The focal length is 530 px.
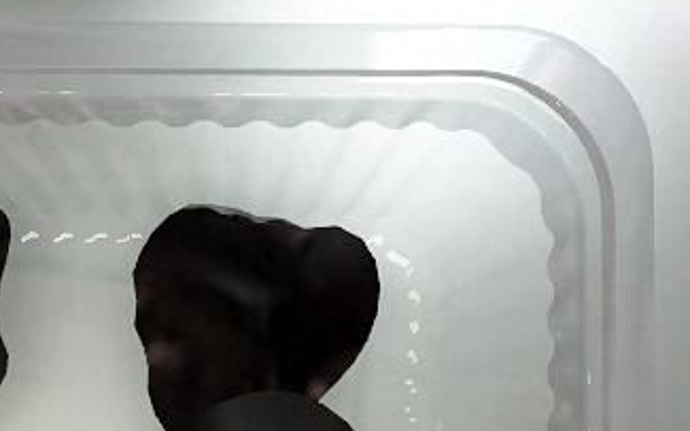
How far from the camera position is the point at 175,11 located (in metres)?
0.11

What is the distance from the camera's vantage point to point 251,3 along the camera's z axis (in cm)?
11.6

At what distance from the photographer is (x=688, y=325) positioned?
117 mm

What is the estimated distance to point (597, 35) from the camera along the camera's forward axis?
0.411ft

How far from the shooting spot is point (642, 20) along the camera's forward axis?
127 mm

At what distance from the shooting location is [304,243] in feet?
0.34
